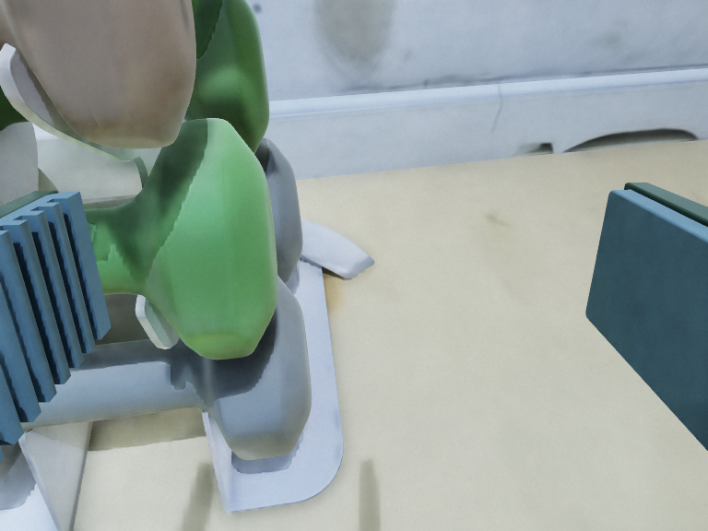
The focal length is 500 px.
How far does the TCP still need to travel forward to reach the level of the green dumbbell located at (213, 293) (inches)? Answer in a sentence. The remaining forward travel before the fingers are even with the green dumbbell located at (213, 293) is 2.3 in.
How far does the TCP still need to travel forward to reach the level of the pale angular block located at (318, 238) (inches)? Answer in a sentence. The remaining forward travel before the fingers are even with the pale angular block located at (318, 238) is 11.6 in.
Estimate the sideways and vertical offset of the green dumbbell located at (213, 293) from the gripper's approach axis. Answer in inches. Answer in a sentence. To line the gripper up with the green dumbbell located at (213, 293) in its own frame, it should move 1.5 in left and 1.4 in down.
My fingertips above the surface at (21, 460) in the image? Yes.
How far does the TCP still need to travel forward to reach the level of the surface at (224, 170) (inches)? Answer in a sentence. The remaining forward travel before the fingers are even with the surface at (224, 170) is 2.9 in.
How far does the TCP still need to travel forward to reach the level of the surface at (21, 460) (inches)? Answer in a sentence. The remaining forward travel before the fingers are even with the surface at (21, 460) is 6.3 in.
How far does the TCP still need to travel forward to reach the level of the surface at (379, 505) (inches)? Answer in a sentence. The remaining forward travel before the fingers are even with the surface at (379, 505) is 5.5 in.
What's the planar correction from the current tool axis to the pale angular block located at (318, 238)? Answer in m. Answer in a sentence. The in-plane displacement from the gripper axis to the pale angular block located at (318, 238) amounts to 0.020 m left and 0.105 m down.
